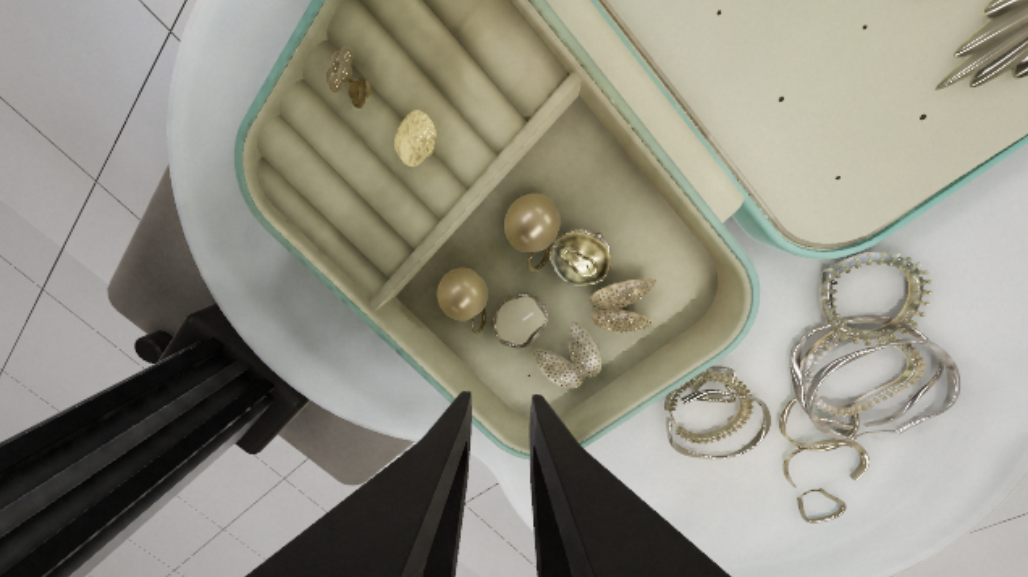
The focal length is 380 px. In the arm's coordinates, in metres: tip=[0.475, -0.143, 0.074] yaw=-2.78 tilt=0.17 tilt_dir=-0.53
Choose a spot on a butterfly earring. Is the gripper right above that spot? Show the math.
Butterfly earring: at (584, 361)
Going straight down, the gripper lands at: (513, 345)
Gap right in the picture ≈ 0.028 m
Gap up in the picture ≈ -0.001 m
Picture right, in the arm's axes = (cos(yaw), sin(yaw)) = (cos(-2.78), sin(-2.78)) = (-0.935, -0.354)
Picture up, in the arm's axes = (-sin(yaw), cos(yaw)) = (0.354, -0.935)
Move = gap right × picture right + gap up × picture up = 0.028 × (-0.935, -0.354) + (-0.001) × (0.354, -0.935) = (-0.027, -0.009) m
Goal = tip + move = (0.475, -0.143) + (-0.027, -0.009) = (0.448, -0.152) m
Length of the move = √((-0.027)² + (-0.009)²) = 0.028 m
Lined up (within 0.02 m)? 0.028 ≥ 0.02, so no
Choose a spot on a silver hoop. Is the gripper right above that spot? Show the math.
Silver hoop: at (797, 348)
Going straight down, the gripper lands at: (513, 345)
Gap right in the picture ≈ 0.108 m
Gap up in the picture ≈ 0.007 m
Picture right, in the arm's axes = (cos(yaw), sin(yaw)) = (cos(-2.78), sin(-2.78)) = (-0.935, -0.354)
Picture up, in the arm's axes = (-sin(yaw), cos(yaw)) = (0.354, -0.935)
Move = gap right × picture right + gap up × picture up = 0.108 × (-0.935, -0.354) + 0.007 × (0.354, -0.935) = (-0.099, -0.045) m
Goal = tip + move = (0.475, -0.143) + (-0.099, -0.045) = (0.376, -0.188) m
Length of the move = √((-0.099)² + (-0.045)²) = 0.109 m
Lined up (within 0.02 m)? 0.109 ≥ 0.02, so no
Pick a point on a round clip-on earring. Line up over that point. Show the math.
Round clip-on earring: at (584, 248)
Going straight down, the gripper lands at: (513, 345)
Gap right in the picture ≈ 0.024 m
Gap up in the picture ≈ 0.042 m
Picture right, in the arm's axes = (cos(yaw), sin(yaw)) = (cos(-2.78), sin(-2.78)) = (-0.935, -0.354)
Picture up, in the arm's axes = (-sin(yaw), cos(yaw)) = (0.354, -0.935)
Move = gap right × picture right + gap up × picture up = 0.024 × (-0.935, -0.354) + 0.042 × (0.354, -0.935) = (-0.008, -0.048) m
Goal = tip + move = (0.475, -0.143) + (-0.008, -0.048) = (0.467, -0.191) m
Length of the move = √((-0.008)² + (-0.048)²) = 0.049 m
Lined up before moving (within 0.02 m)? 0.049 ≥ 0.02, so no
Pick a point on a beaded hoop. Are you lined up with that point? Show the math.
Beaded hoop: at (904, 264)
Going straight down, the gripper lands at: (513, 345)
Gap right in the picture ≈ 0.130 m
Gap up in the picture ≈ 0.041 m
Picture right, in the arm's axes = (cos(yaw), sin(yaw)) = (cos(-2.78), sin(-2.78)) = (-0.935, -0.354)
Picture up, in the arm's axes = (-sin(yaw), cos(yaw)) = (0.354, -0.935)
Move = gap right × picture right + gap up × picture up = 0.130 × (-0.935, -0.354) + 0.041 × (0.354, -0.935) = (-0.107, -0.084) m
Goal = tip + move = (0.475, -0.143) + (-0.107, -0.084) = (0.368, -0.227) m
Length of the move = √((-0.107)² + (-0.084)²) = 0.136 m
Lined up (within 0.02 m)? 0.136 ≥ 0.02, so no
